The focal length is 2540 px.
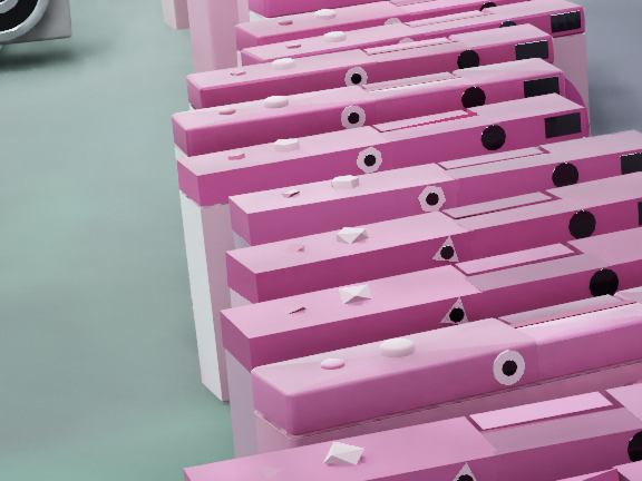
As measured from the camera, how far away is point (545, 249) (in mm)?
603

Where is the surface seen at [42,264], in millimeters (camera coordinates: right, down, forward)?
(-92, 8, 843)

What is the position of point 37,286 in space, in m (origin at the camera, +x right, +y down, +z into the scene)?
(-0.092, 0.015, 0.820)

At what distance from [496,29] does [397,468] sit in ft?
1.198

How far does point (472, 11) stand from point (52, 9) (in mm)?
319

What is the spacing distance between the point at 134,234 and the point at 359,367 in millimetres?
351

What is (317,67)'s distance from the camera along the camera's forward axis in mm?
796

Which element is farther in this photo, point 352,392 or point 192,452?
point 192,452

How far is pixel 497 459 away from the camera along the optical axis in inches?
18.98

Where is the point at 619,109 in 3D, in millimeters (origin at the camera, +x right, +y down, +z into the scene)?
(116, -51, 989)

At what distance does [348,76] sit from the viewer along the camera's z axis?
2.605ft

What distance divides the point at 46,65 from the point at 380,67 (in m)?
0.359

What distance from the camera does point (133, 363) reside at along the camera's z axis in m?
0.744

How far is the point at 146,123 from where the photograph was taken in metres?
1.016

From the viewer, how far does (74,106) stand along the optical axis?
105.0cm

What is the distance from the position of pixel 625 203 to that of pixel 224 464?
0.182 metres

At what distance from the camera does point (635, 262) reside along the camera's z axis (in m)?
0.590

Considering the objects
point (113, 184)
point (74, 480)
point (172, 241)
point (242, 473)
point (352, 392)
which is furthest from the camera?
point (113, 184)

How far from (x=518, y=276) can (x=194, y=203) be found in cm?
13.9

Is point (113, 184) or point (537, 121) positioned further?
point (113, 184)

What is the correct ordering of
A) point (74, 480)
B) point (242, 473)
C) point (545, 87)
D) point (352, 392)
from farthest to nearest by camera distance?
1. point (545, 87)
2. point (74, 480)
3. point (352, 392)
4. point (242, 473)

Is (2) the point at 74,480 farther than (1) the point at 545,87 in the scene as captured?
No

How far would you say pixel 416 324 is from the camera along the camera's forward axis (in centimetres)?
57.5
